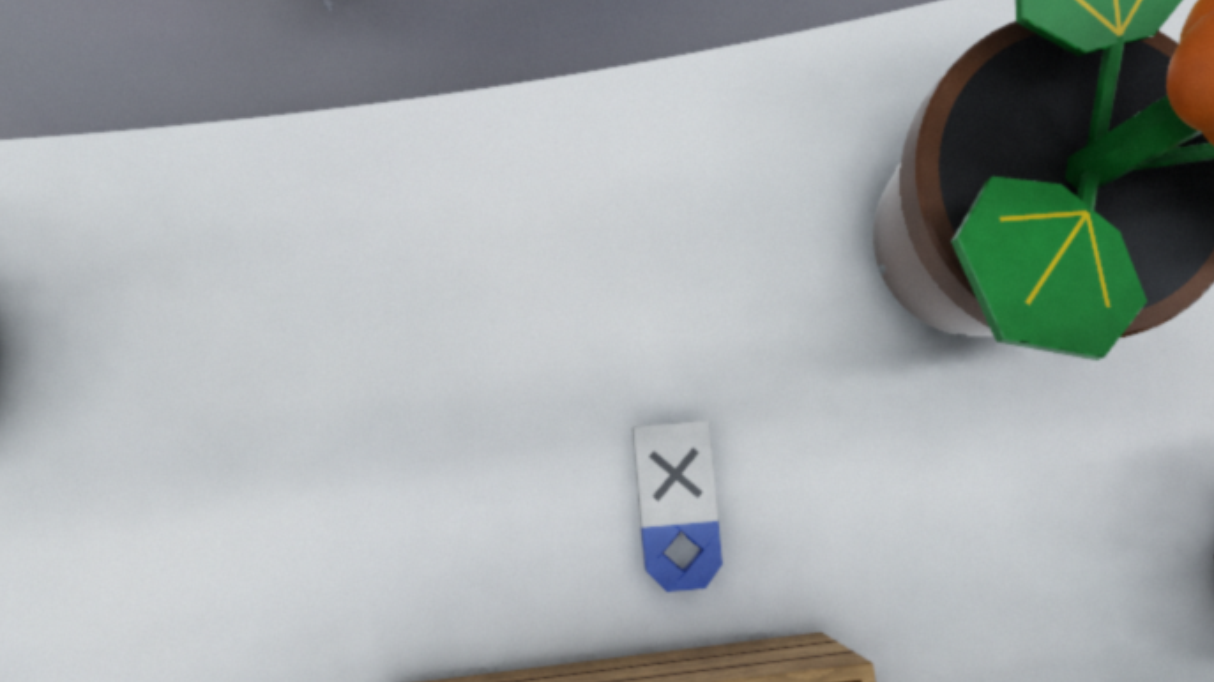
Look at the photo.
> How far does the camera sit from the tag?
The camera is 21.3cm from the tag.
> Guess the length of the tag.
Somewhere around 5.2cm.
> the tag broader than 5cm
No
